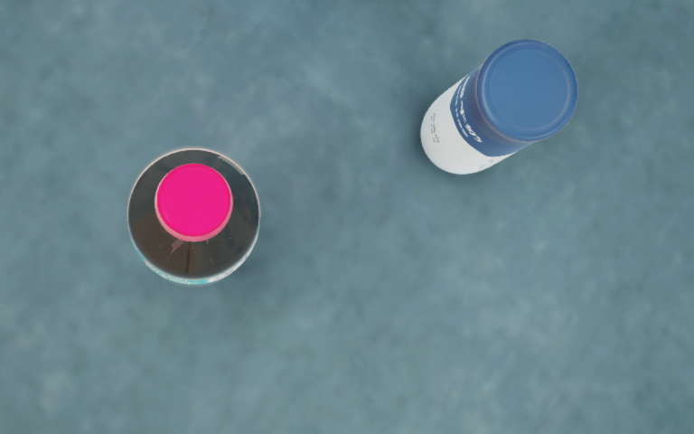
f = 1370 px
<question>Find the real distance, not the image one, between the spot at 166,348 and the spot at 206,420.</question>
<answer>4.8 cm</answer>
<question>Tell me which of the spot at 467,93 and the spot at 12,85 sits nearer to the lens.</question>
<answer>The spot at 467,93</answer>
<question>What distance separates the spot at 179,375 from the spot at 76,287?</question>
<answer>7.8 cm</answer>
<question>Quick sanity check: the spot at 76,287 more than 100 cm out from the camera?</question>
<answer>No</answer>
<question>Estimate the distance between the camera and the spot at 179,375.</question>
<answer>79.2 cm</answer>
<question>What depth does the camera see the spot at 31,337 at?</question>
<answer>78.4 cm</answer>
<question>Between the spot at 12,85 and the spot at 467,93, how far is it?</question>
<answer>27.9 cm</answer>
